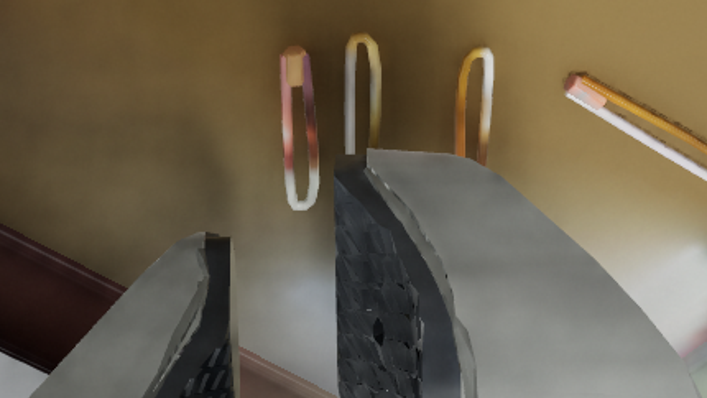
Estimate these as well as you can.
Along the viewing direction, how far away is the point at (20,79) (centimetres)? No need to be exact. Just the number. 14
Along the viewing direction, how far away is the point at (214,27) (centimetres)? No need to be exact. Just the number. 14
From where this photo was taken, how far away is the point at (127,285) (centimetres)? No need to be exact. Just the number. 16
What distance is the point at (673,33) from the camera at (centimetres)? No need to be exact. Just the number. 14
